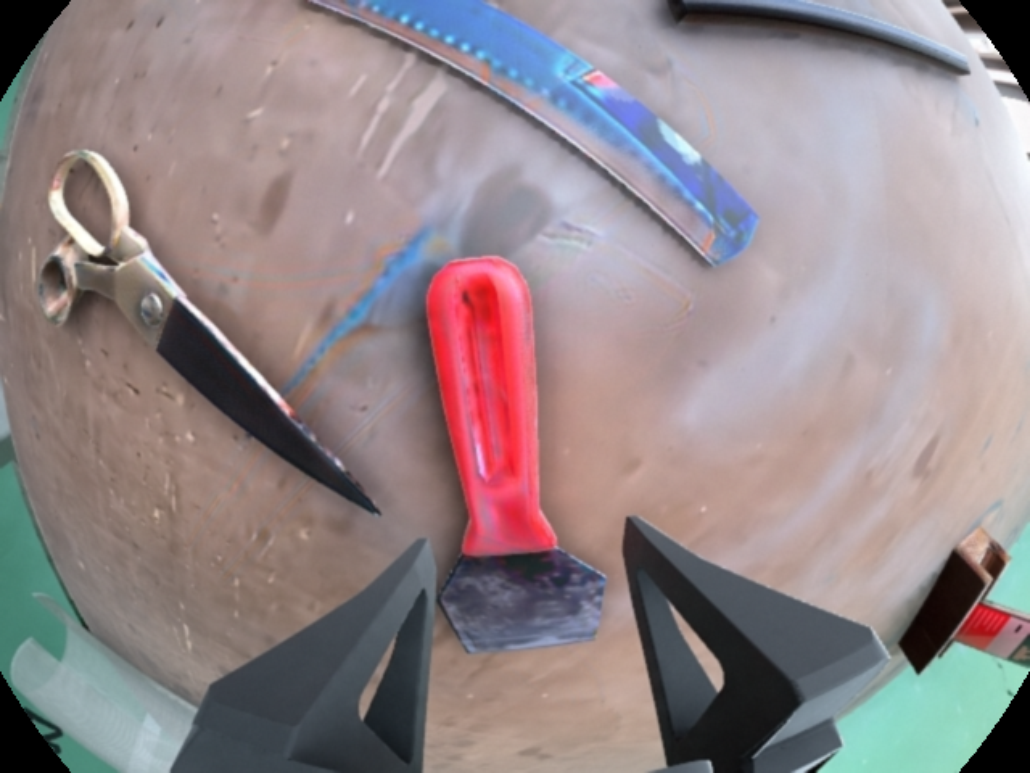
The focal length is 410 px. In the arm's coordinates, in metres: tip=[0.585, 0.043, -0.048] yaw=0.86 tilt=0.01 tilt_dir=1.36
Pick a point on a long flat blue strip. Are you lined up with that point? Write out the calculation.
Long flat blue strip: pixel (551, 99)
Going straight down, the gripper lands at: (524, 498)
Gap right in the image ~ 0.016 m
Gap up in the image ~ 0.124 m
Image right, in the arm's axes = (cos(yaw), sin(yaw)) = (cos(0.86), sin(0.86)) = (0.652, 0.758)
Image up, in the arm's axes = (-sin(yaw), cos(yaw)) = (-0.758, 0.652)
Move = gap right * image right + gap up * image up = 0.016 * (0.652, 0.758) + 0.124 * (-0.758, 0.652) = (-0.084, 0.093) m
Goal = tip + move = (0.585, 0.043) + (-0.084, 0.093) = (0.501, 0.136) m
Length of the move = sqrt((-0.084)**2 + 0.093**2) = 0.125 m
Lined up (within 0.02 m)? 0.125 >= 0.02, so no
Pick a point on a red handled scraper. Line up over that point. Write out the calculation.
Red handled scraper: pixel (531, 590)
Going straight down, the gripper lands at: (524, 498)
Gap right in the image ~ 0.001 m
Gap up in the image ~ -0.060 m
Image right, in the arm's axes = (cos(yaw), sin(yaw)) = (cos(0.86), sin(0.86)) = (0.652, 0.758)
Image up, in the arm's axes = (-sin(yaw), cos(yaw)) = (-0.758, 0.652)
Move = gap right * image right + gap up * image up = 0.001 * (0.652, 0.758) + (-0.060) * (-0.758, 0.652) = (0.046, -0.038) m
Goal = tip + move = (0.585, 0.043) + (0.046, -0.038) = (0.631, 0.005) m
Length of the move = sqrt(0.046**2 + (-0.038)**2) = 0.060 m
Lined up before moving (within 0.02 m)? 0.060 >= 0.02, so no
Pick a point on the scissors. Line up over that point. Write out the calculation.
Scissors: pixel (237, 380)
Going straight down, the gripper lands at: (524, 498)
Gap right in the image ~ -0.093 m
Gap up in the image ~ 0.048 m
Image right, in the arm's axes = (cos(yaw), sin(yaw)) = (cos(0.86), sin(0.86)) = (0.652, 0.758)
Image up, in the arm's axes = (-sin(yaw), cos(yaw)) = (-0.758, 0.652)
Move = gap right * image right + gap up * image up = -0.093 * (0.652, 0.758) + 0.048 * (-0.758, 0.652) = (-0.097, -0.039) m
Goal = tip + move = (0.585, 0.043) + (-0.097, -0.039) = (0.488, 0.004) m
Length of the move = sqrt((-0.097)**2 + (-0.039)**2) = 0.105 m
Lined up before moving (within 0.02 m)? 0.105 >= 0.02, so no
